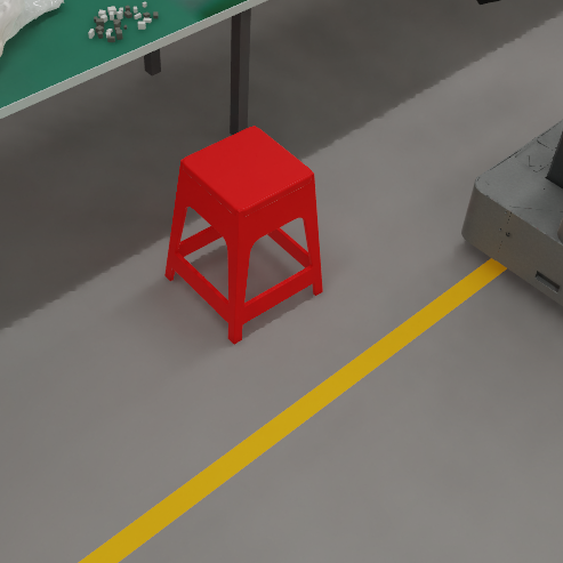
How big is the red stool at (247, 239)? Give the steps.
Real size ≈ 46.0 cm
Endpoints: (195, 151), (284, 300)
Size in the image = sqrt((284 - 195)^2 + (300 - 151)^2) = 174 px
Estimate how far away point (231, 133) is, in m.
3.044
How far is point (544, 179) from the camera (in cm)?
259.6
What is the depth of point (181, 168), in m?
2.316
